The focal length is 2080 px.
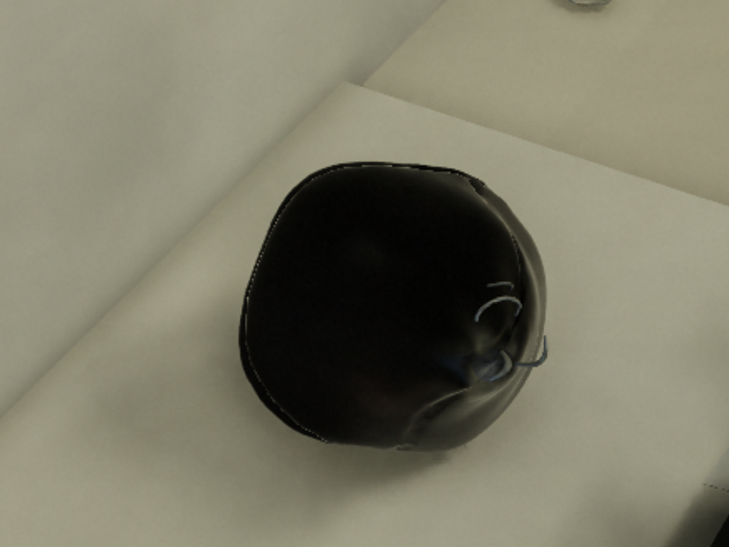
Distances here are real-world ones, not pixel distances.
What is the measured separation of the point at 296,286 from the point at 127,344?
0.06 metres

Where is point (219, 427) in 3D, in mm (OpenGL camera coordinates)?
(-29, -30, -409)

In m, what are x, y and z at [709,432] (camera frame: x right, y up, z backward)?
(0.069, -0.032, -0.413)

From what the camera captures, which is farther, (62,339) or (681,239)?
(681,239)

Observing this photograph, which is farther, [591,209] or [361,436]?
[591,209]

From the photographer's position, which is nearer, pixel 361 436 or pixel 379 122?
pixel 361 436

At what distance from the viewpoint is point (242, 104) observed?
1.518 ft

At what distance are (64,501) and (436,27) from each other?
19.8 centimetres

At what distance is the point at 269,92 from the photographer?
1.552 ft

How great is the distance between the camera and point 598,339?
0.43m

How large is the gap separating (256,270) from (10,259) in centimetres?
4.8

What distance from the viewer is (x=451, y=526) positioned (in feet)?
1.28

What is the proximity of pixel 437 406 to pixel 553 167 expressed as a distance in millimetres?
124

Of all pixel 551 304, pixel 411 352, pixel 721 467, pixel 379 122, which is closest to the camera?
pixel 411 352

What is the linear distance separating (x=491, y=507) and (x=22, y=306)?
3.87 inches

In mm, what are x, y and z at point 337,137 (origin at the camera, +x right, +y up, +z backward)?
(-6, 32, -489)

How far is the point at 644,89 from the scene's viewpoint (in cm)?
52.1

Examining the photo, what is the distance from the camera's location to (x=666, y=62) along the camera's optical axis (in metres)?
0.53

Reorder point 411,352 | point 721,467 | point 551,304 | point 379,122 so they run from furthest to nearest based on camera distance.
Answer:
point 379,122, point 551,304, point 721,467, point 411,352

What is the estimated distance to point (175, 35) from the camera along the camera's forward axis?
0.43 metres

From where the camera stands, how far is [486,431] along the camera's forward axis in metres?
0.41

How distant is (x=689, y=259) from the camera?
45.7cm

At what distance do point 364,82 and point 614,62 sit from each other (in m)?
0.07
